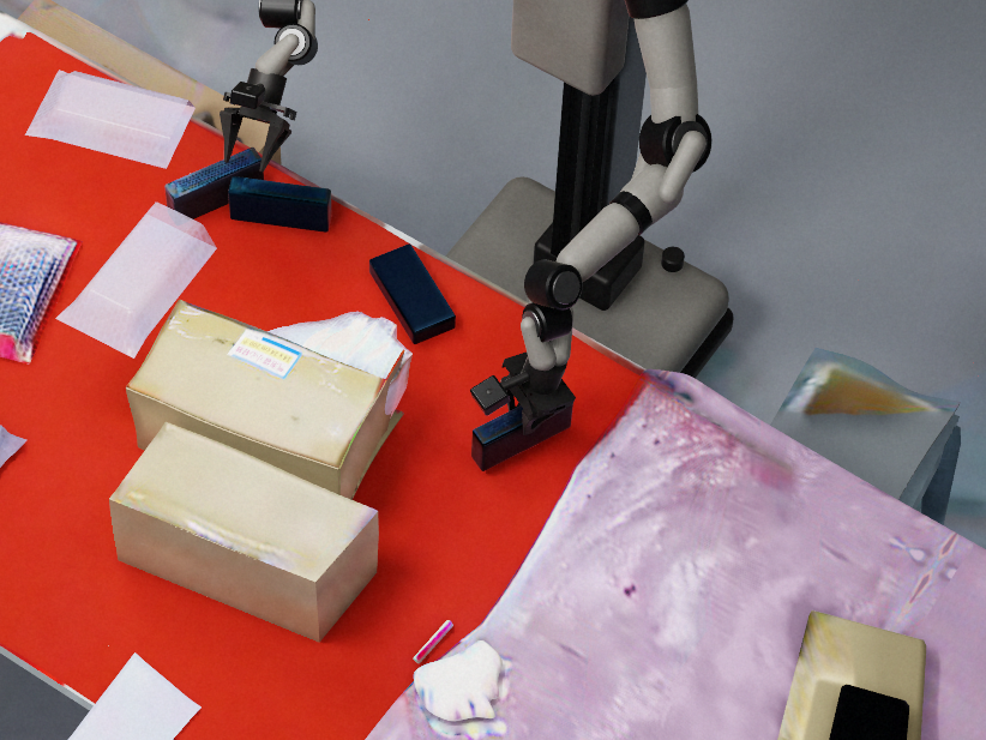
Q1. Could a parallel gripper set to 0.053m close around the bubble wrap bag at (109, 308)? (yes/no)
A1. no

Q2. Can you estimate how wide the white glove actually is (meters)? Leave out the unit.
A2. 0.11

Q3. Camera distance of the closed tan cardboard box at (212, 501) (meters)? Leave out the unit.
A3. 3.83

